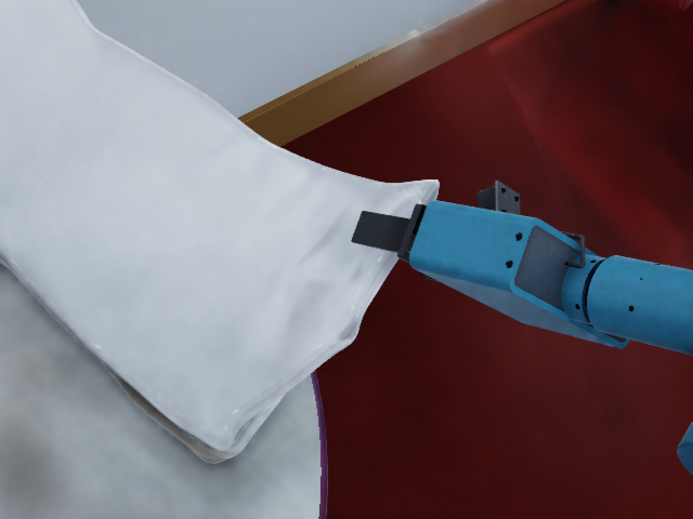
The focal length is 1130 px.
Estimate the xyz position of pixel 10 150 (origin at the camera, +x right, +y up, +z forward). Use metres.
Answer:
(-0.289, 0.093, 0.969)

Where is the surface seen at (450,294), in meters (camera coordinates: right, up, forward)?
(0.167, -0.056, 1.802)

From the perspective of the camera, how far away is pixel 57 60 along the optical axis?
40.09 inches

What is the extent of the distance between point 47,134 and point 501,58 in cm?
121.6

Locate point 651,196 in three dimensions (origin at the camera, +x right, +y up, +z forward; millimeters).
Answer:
(511, 106, 1889)

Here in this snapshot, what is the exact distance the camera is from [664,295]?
0.638 meters

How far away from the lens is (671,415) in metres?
1.697

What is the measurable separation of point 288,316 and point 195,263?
9.4 cm

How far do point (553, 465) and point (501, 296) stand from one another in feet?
3.363

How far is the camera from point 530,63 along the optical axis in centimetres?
203.1

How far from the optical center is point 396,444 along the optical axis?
1679 mm

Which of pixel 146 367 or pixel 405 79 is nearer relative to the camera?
pixel 146 367

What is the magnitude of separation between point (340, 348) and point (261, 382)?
67mm

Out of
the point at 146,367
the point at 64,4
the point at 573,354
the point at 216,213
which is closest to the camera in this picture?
the point at 146,367

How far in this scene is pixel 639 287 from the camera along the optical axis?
0.651m

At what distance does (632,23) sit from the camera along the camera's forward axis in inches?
81.67

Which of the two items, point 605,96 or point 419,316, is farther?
point 605,96

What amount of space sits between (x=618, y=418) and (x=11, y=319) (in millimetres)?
1031

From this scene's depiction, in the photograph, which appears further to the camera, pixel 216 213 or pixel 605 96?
pixel 605 96

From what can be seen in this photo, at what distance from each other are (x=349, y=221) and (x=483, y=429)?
87.0 cm

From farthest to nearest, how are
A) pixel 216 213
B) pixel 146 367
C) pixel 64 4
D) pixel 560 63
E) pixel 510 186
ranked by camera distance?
pixel 560 63 > pixel 510 186 > pixel 64 4 > pixel 216 213 > pixel 146 367

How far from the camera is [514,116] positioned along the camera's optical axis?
77.71 inches

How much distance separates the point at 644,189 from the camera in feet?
6.220
